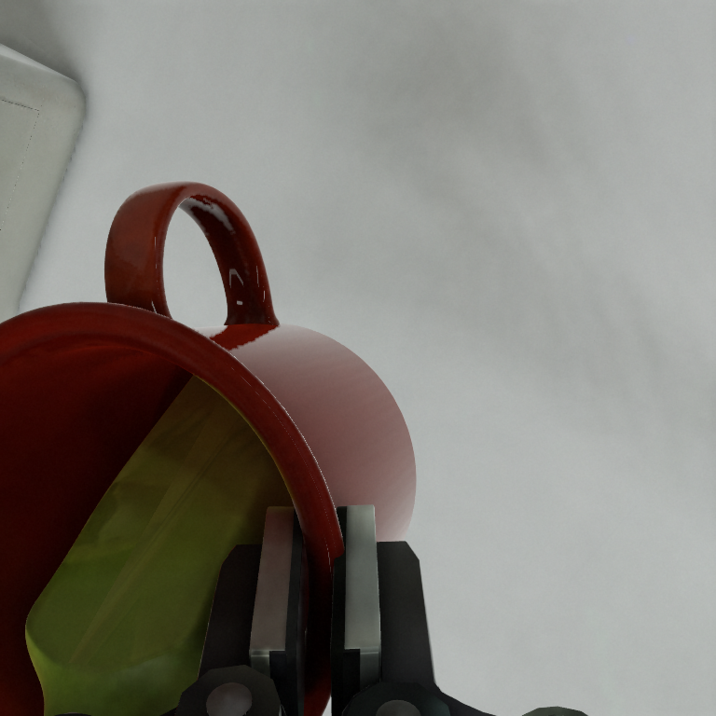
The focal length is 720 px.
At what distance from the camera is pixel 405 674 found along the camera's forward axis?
0.093 meters

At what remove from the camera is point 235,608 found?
0.343 ft

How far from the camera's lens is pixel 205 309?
1.146 feet

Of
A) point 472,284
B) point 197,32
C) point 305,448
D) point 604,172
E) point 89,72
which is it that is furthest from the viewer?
point 89,72

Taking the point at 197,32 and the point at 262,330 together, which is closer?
the point at 262,330

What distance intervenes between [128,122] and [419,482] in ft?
0.732

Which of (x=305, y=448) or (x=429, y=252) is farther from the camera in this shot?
(x=429, y=252)

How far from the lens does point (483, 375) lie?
307 millimetres

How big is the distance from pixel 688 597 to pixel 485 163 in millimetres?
193

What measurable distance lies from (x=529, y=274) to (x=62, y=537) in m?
0.203

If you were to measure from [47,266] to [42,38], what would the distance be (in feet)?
0.376

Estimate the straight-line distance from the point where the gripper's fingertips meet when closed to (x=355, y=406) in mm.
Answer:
36

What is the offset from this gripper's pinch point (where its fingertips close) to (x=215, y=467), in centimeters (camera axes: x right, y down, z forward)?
(-2.4, -1.0, 2.2)

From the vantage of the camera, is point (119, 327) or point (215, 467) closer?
point (119, 327)

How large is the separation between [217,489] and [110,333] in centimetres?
4.2

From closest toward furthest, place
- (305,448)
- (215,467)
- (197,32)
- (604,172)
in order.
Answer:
(305,448) < (215,467) < (604,172) < (197,32)

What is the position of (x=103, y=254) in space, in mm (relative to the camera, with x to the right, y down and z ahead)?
(-129, -52, 366)

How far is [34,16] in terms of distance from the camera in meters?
0.366

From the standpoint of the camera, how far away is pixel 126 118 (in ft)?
1.161

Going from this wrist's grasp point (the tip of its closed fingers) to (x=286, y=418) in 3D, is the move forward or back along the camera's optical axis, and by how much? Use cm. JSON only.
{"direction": "back", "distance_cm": 1.7}

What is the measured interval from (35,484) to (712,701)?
0.272 metres

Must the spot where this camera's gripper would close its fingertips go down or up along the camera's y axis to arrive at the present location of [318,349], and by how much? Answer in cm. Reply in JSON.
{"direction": "up", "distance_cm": 3.5}

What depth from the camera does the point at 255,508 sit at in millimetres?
139

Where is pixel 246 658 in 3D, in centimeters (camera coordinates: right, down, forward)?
(-1.5, 4.0, 9.5)

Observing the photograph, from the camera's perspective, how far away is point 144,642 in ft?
0.391

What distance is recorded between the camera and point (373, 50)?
1.014 ft

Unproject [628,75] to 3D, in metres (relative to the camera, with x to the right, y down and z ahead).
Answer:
(0.104, -0.108, 0.276)
